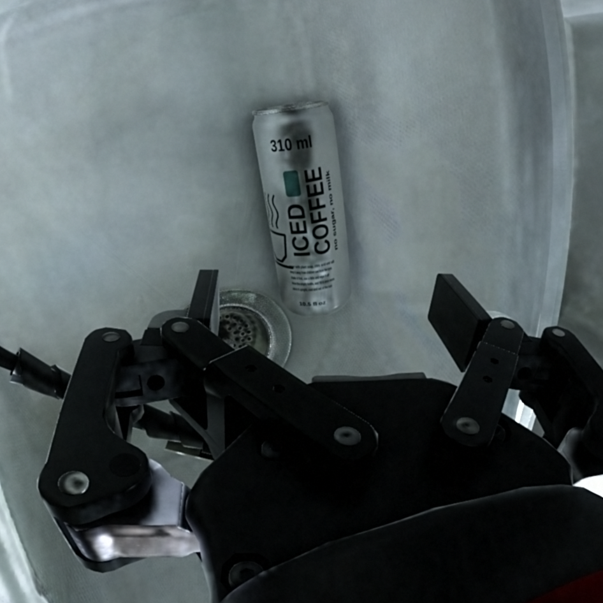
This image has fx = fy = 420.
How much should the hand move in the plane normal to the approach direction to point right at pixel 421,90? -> Correction is 0.060 metres right and 0.080 metres up.
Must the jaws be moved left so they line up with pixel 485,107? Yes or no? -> no
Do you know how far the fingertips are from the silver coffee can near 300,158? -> Roughly 0.122 metres.
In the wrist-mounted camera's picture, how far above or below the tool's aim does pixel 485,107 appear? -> Moving 0.075 metres up aligns it.
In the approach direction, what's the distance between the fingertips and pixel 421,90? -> That'd be 0.061 metres.
